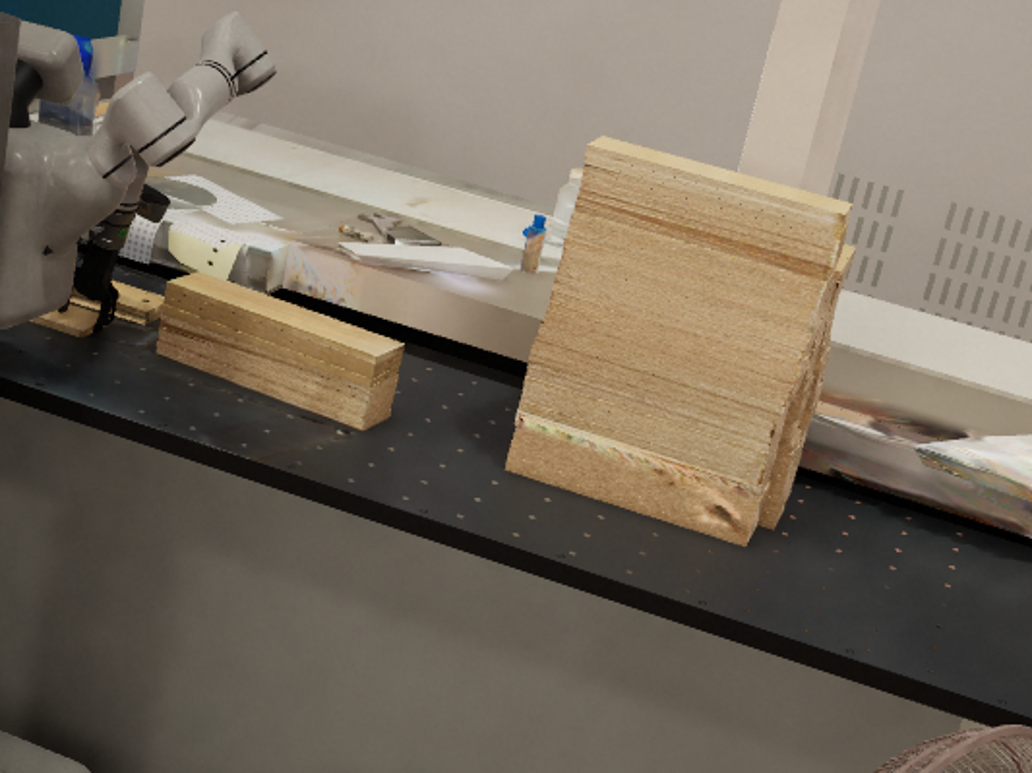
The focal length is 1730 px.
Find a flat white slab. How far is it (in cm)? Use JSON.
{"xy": [423, 260], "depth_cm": 307.1}
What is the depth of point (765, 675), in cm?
250.7
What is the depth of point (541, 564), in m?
2.339
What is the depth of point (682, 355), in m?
2.470
